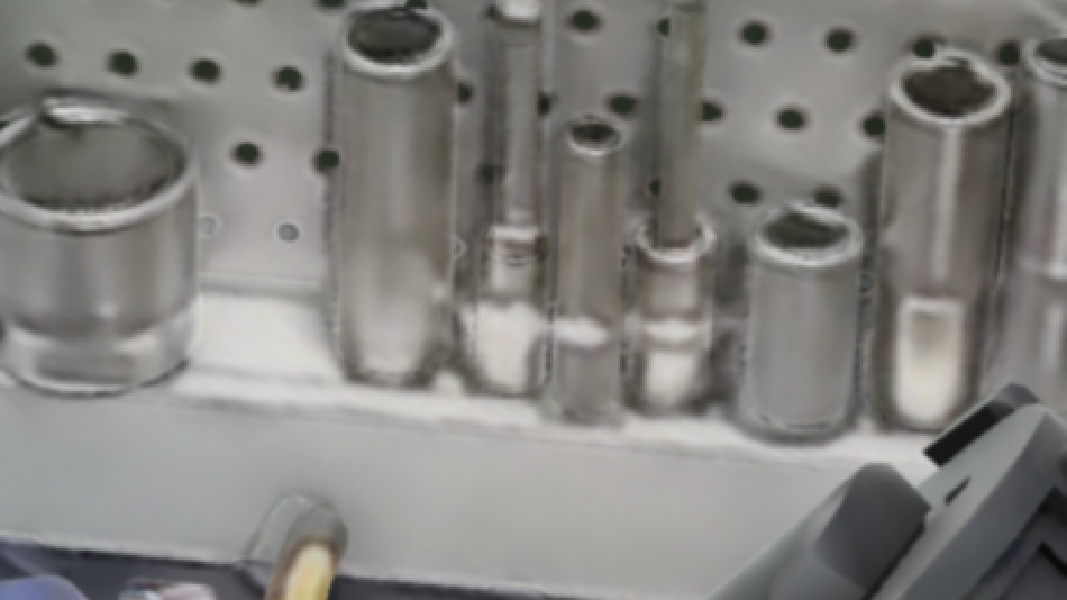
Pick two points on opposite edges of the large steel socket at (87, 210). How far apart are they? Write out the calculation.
Actual size ≈ 5.4 cm
Edge pixels: (87, 105), (87, 392)
Apparent size = 392 − 105 = 287 px
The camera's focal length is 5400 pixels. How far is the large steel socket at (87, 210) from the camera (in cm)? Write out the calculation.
Depth = focal length × actual size ÷ apparent size = 5400 × 5.4 ÷ 287 = 101.6 cm
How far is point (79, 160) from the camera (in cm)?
100.2
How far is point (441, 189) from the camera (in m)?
0.975
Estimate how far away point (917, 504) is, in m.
0.463
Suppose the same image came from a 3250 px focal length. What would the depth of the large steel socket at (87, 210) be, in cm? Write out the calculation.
Depth = focal length × actual size ÷ apparent size = 3250 × 5.4 ÷ 287 = 61.1 cm
